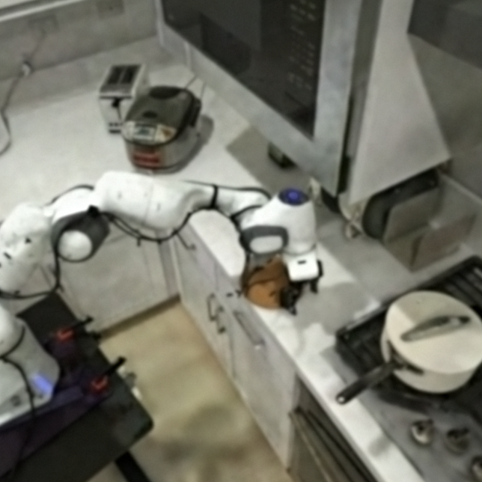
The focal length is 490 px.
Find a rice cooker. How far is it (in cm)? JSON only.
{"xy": [157, 137], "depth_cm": 163.0}
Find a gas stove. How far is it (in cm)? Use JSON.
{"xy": [351, 328], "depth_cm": 119.4}
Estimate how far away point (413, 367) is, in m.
1.005
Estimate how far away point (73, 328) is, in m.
1.508
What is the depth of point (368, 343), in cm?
121.7
